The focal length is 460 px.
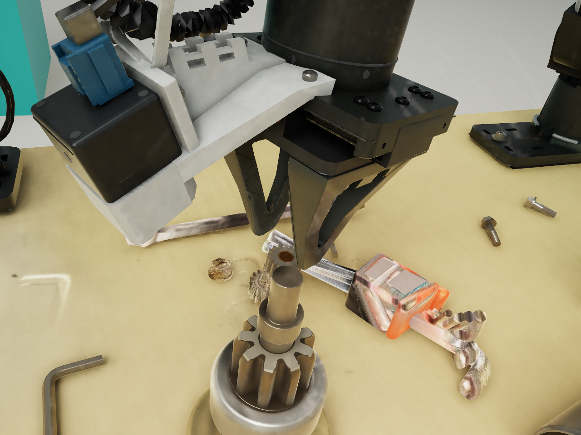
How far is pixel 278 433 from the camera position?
6.04 inches

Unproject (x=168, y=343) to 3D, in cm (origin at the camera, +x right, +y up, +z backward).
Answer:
(-6.5, -6.7, -24.4)

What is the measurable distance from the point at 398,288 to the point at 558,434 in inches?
3.89

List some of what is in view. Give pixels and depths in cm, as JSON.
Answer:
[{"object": "short bolt", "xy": [485, 225], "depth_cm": 36.1}, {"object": "hex key", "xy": [46, 418], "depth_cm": 20.0}]

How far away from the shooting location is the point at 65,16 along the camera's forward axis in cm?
11.3

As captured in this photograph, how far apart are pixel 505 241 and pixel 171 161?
0.294 metres

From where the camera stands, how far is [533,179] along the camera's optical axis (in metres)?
0.442

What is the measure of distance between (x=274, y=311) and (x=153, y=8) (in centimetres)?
10.3

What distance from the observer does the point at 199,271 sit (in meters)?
0.289

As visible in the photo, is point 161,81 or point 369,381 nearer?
point 161,81

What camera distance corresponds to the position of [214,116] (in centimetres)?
15.7

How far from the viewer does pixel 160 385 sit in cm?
22.5

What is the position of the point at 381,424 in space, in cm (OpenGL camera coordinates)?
(4.4, -10.1, -22.4)

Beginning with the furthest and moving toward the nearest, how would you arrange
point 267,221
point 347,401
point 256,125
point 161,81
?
point 267,221, point 347,401, point 256,125, point 161,81

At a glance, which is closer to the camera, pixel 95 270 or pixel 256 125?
pixel 256 125

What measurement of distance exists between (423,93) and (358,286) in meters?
0.120

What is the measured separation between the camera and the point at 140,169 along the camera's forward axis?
140mm

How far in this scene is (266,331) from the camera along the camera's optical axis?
0.475 feet
